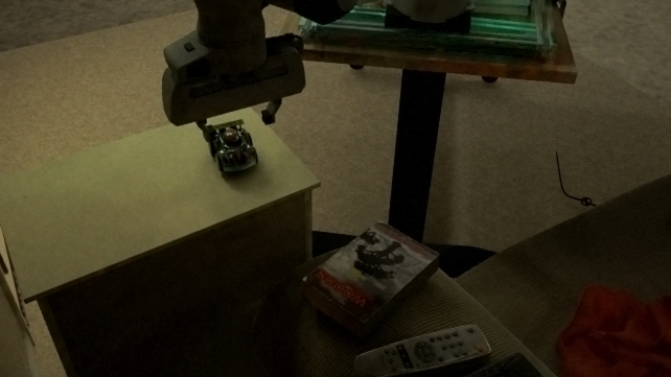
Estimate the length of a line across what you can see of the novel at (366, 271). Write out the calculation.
True size ≈ 11.1 cm
Edge pixels: (343, 247), (398, 305)
Apparent size = √((398 - 343)² + (305 - 247)²) = 80 px
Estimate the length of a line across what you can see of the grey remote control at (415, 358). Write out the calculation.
True size ≈ 17.1 cm
Edge pixels: (353, 374), (488, 340)
Apparent size = √((488 - 353)² + (374 - 340)²) = 139 px
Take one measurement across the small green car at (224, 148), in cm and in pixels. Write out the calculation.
True size ≈ 6.5 cm
Edge pixels: (210, 152), (251, 141)
Apparent size = √((251 - 210)² + (152 - 141)²) = 42 px
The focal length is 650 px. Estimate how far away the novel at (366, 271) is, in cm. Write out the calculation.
Depth = focal length · true size / apparent size = 650 · 11.1 / 80 = 90.2 cm
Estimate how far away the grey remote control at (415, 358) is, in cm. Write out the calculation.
Depth = focal length · true size / apparent size = 650 · 17.1 / 139 = 80.0 cm
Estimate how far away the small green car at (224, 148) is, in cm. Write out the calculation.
Depth = focal length · true size / apparent size = 650 · 6.5 / 42 = 100.6 cm
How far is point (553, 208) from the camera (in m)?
2.004
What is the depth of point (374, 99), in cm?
247.9
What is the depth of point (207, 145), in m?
1.033
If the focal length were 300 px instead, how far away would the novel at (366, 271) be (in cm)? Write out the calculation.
Depth = focal length · true size / apparent size = 300 · 11.1 / 80 = 41.6 cm
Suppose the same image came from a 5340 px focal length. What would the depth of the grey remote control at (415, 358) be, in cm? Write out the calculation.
Depth = focal length · true size / apparent size = 5340 · 17.1 / 139 = 656.9 cm
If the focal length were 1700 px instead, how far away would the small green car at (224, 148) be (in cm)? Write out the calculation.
Depth = focal length · true size / apparent size = 1700 · 6.5 / 42 = 263.1 cm
